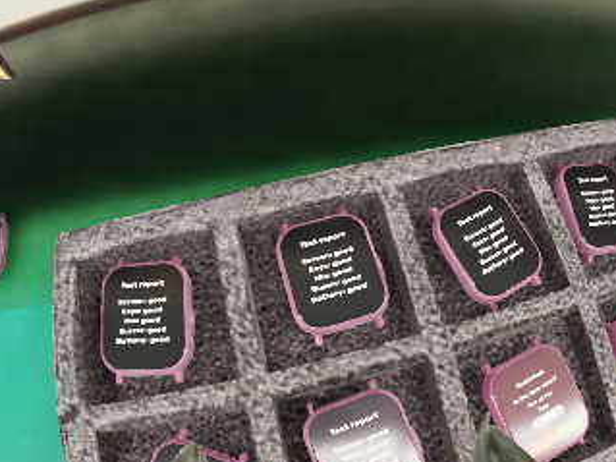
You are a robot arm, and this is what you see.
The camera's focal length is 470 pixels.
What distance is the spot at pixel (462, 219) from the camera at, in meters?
0.184m
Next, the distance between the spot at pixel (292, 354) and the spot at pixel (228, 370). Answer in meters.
0.026m
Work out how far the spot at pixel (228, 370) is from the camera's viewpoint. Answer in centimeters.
17.8cm
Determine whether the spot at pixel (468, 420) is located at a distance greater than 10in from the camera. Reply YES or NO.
NO
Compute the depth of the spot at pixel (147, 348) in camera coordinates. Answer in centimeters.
16.5cm
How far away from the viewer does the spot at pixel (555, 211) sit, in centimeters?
18.5cm
